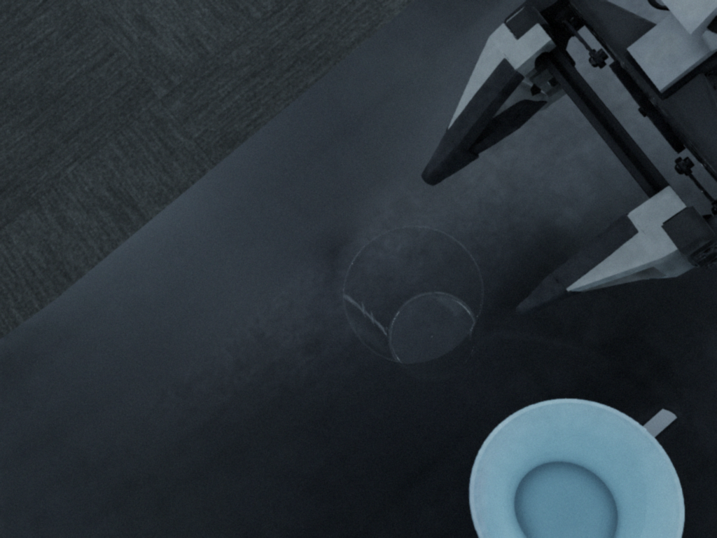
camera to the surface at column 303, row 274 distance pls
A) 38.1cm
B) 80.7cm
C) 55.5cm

C) 55.5cm

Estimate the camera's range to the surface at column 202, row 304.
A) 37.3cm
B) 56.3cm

B) 56.3cm

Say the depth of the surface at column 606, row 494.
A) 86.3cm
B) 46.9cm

B) 46.9cm

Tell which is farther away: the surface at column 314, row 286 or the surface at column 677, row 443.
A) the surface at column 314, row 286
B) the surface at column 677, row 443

A) the surface at column 314, row 286

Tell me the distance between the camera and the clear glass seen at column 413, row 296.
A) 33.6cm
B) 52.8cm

B) 52.8cm

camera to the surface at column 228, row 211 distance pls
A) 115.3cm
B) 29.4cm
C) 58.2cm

C) 58.2cm

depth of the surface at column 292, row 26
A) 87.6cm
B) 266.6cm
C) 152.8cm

C) 152.8cm

